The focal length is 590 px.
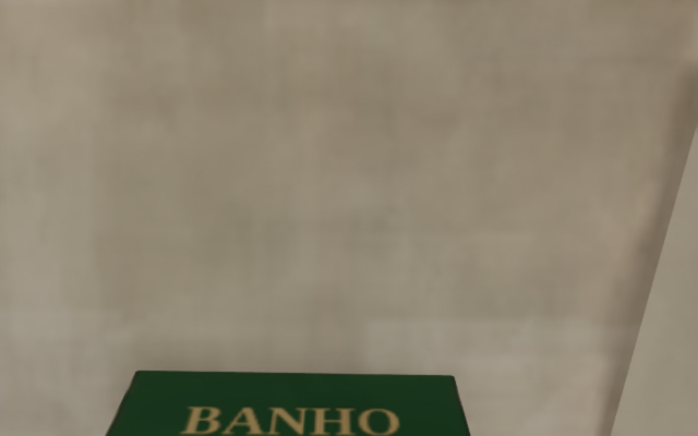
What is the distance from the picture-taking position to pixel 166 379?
9.2 centimetres

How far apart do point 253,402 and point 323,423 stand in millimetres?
11

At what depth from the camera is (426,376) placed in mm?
95

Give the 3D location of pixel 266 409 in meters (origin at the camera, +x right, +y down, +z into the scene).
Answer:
(-0.012, 0.028, 0.087)

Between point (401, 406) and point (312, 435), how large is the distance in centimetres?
1.5

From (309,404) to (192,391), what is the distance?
0.018 m

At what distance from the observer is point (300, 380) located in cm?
9.3

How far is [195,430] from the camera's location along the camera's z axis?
0.272 feet

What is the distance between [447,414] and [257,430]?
28 mm

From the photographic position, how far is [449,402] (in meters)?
0.090

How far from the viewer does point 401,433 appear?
84 millimetres

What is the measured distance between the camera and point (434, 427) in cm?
8.5

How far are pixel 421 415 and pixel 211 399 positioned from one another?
0.031 meters

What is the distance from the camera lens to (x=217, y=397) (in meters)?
0.089

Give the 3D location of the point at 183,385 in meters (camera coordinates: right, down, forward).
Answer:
(-0.026, 0.026, 0.091)

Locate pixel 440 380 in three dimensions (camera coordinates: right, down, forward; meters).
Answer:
(0.015, 0.026, 0.094)

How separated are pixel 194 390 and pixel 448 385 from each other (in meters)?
0.040

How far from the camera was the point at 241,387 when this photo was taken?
0.091 m
